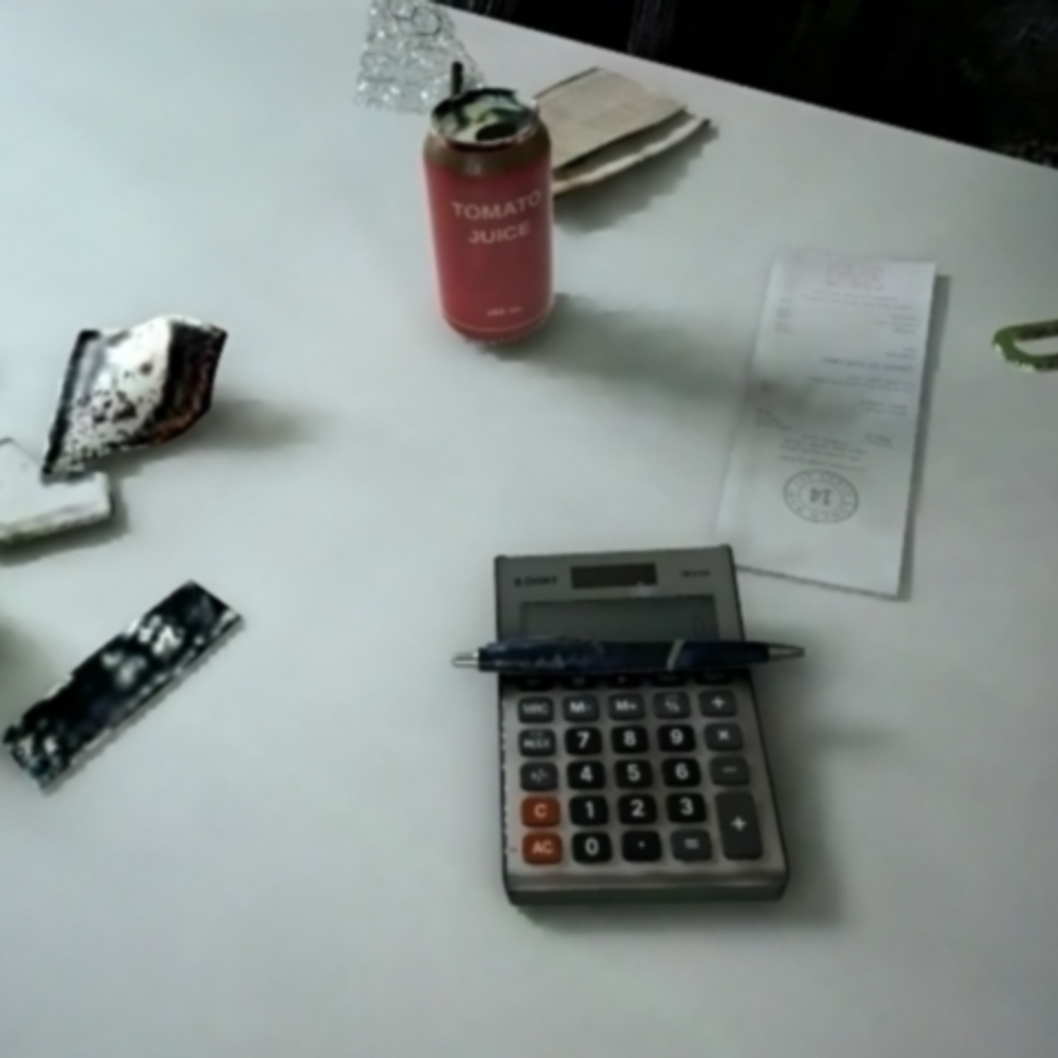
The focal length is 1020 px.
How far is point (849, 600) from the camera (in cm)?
44.8
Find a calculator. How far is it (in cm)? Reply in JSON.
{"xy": [699, 794], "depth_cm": 37.8}
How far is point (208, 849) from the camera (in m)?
0.400
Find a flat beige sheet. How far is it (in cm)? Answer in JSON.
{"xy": [596, 135], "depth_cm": 68.1}
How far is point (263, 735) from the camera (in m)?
0.432
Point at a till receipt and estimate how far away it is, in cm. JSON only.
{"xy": [849, 508], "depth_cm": 47.9}
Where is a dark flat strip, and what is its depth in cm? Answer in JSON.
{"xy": [98, 679], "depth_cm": 45.4}
